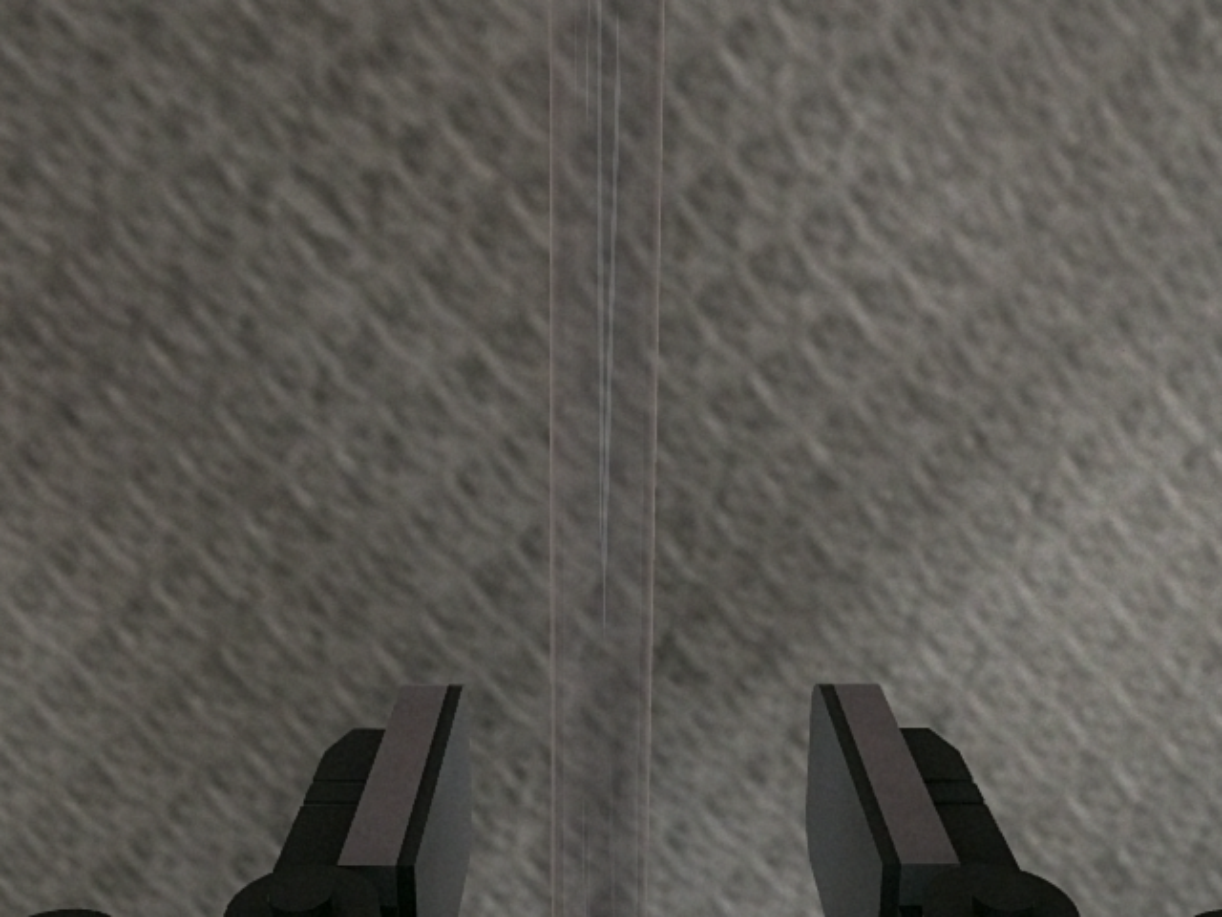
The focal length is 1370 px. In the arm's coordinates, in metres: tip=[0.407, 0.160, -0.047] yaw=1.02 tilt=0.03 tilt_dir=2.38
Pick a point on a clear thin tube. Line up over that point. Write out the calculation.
Clear thin tube: at (587, 809)
Spot straight below the gripper: (635, 678)
Error right in the picture ≈ -0.007 m
Error up in the picture ≈ -0.018 m
Picture right, in the arm's axes = (cos(yaw), sin(yaw)) = (cos(1.02), sin(1.02)) = (0.523, 0.852)
Picture up, in the arm's axes = (-sin(yaw), cos(yaw)) = (-0.852, 0.523)
Move = error right × picture right + error up × picture up = -0.007 × (0.523, 0.852) + (-0.018) × (-0.852, 0.523) = (0.012, -0.015) m
Target = tip + move = (0.407, 0.160) + (0.012, -0.015) = (0.419, 0.145) m
Distance to move = √(0.012² + (-0.015)²) = 0.019 m
Lined up already (within 0.02 m)? 0.019 < 0.02, so yes
